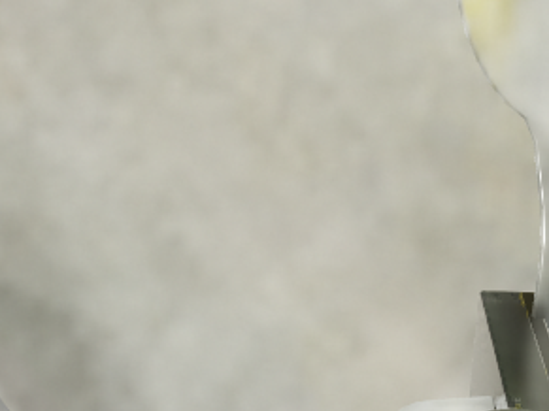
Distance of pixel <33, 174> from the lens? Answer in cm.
around 42.4 cm
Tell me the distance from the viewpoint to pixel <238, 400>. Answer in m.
around 0.445 m
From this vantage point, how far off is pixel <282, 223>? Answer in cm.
around 42.5 cm
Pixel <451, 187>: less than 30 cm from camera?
nope
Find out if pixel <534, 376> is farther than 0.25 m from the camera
nope
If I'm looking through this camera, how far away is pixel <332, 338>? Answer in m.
around 0.436 m
